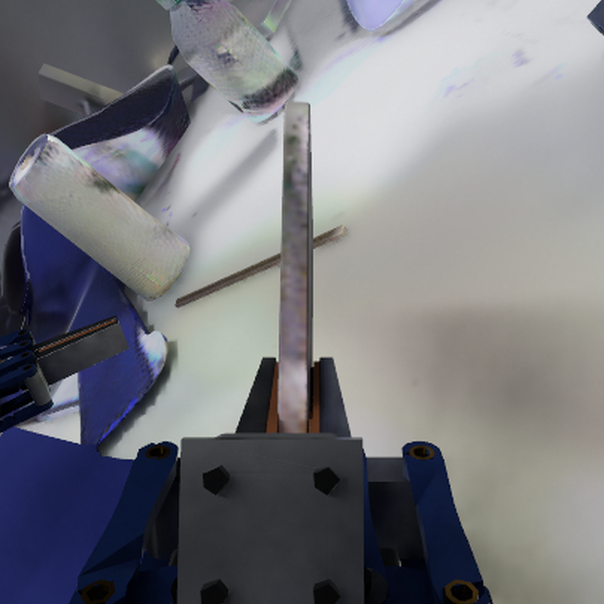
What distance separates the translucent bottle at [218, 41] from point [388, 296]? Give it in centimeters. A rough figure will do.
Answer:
39 centimeters.
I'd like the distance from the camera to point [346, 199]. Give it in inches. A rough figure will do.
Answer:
22 inches.
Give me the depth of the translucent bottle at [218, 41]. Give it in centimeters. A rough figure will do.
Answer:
71 centimeters.
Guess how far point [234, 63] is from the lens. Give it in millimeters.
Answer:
723 millimeters.
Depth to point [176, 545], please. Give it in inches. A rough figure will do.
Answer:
7 inches.
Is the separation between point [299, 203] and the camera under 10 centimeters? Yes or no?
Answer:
No.
